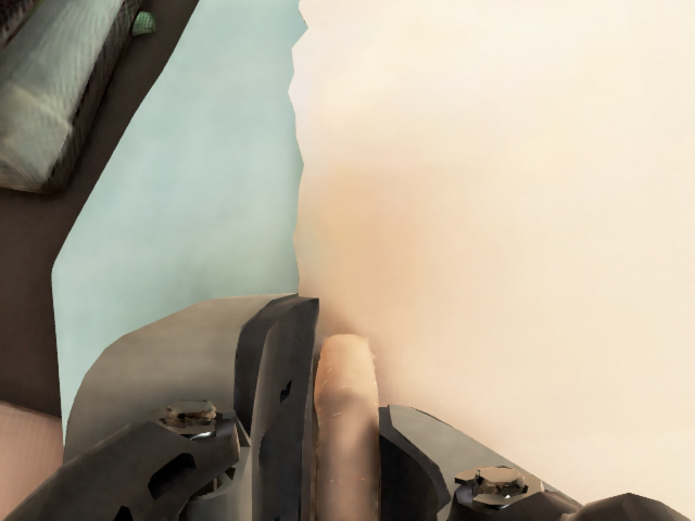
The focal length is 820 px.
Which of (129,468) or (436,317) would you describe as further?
(436,317)

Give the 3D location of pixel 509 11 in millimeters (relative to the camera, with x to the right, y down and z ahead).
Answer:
(34, -53, 174)

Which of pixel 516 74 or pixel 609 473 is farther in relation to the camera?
pixel 516 74

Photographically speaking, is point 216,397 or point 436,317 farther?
point 436,317

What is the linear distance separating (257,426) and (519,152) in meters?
0.088

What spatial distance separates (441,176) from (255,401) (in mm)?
82

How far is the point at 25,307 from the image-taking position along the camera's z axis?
232 mm

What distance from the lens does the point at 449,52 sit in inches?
6.74

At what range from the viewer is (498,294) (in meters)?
0.146

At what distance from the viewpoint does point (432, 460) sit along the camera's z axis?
0.102 metres

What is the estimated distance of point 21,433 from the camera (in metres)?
0.210

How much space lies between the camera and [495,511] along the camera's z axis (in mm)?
77

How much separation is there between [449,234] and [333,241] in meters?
0.022

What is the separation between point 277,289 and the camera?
0.648 feet

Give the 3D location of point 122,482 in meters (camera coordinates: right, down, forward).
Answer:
(-0.018, 0.018, 0.065)

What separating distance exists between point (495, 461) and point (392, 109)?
0.086 meters

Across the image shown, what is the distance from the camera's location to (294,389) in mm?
106
